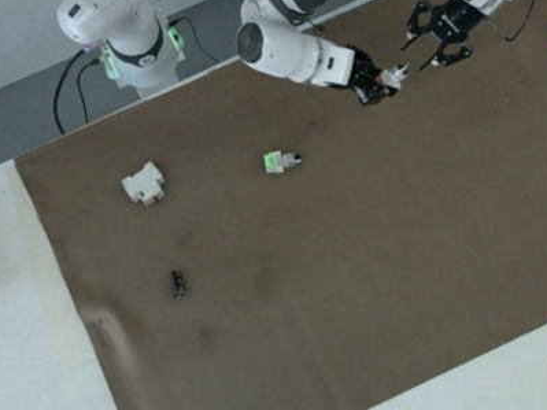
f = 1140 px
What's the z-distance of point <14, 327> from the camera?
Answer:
~2.36 metres
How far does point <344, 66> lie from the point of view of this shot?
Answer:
~2.01 metres
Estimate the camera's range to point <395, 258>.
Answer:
~2.33 metres
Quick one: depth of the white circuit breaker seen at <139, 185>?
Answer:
~2.39 metres
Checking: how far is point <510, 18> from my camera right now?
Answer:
~2.45 metres
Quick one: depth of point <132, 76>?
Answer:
~2.56 metres
